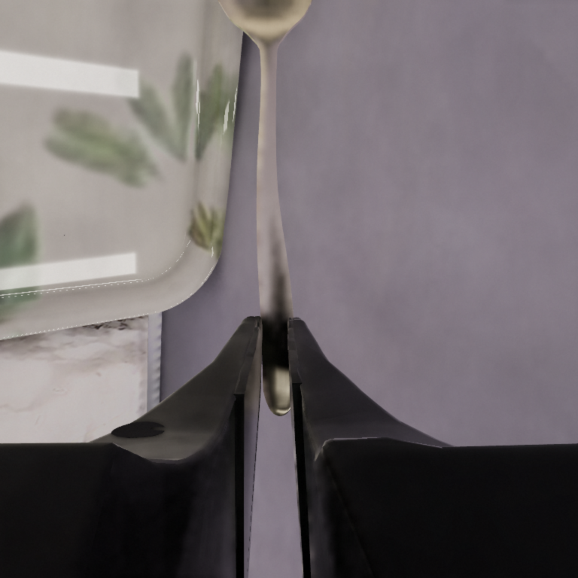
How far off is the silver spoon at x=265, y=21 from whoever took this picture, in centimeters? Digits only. 15.8
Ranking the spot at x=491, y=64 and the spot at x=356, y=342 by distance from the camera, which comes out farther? spot at x=356, y=342
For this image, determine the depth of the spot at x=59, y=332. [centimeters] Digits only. 25.8
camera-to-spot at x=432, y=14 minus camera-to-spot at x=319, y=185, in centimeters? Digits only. -4.9
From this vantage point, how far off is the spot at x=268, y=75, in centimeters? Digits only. 14.7
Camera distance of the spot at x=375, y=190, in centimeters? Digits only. 20.2
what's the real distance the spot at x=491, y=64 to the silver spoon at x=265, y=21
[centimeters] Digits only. 8.0
